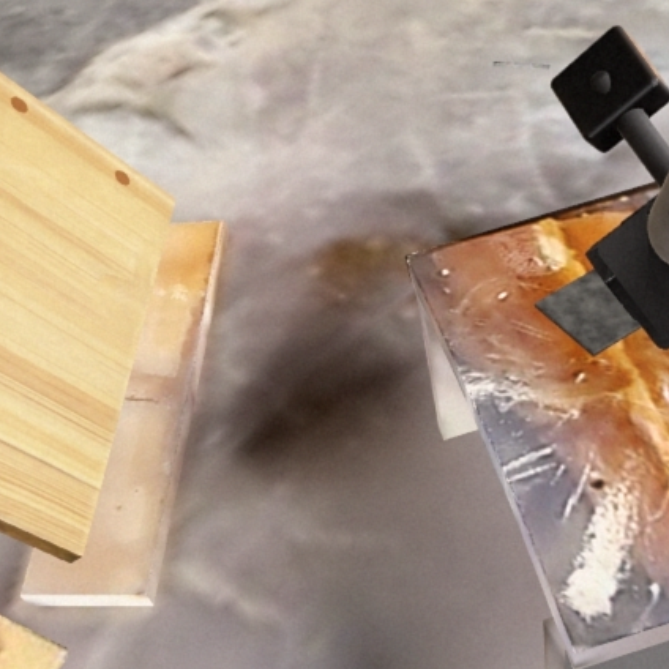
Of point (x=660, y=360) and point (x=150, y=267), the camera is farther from point (x=150, y=267).
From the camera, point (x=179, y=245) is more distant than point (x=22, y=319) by 17.8 cm.
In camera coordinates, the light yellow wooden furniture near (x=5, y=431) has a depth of 80.6 cm.
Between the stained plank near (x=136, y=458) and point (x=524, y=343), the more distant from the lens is the stained plank near (x=136, y=458).
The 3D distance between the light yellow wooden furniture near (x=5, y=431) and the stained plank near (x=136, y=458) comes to 11.8 cm.
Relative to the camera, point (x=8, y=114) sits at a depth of 98.0 cm.
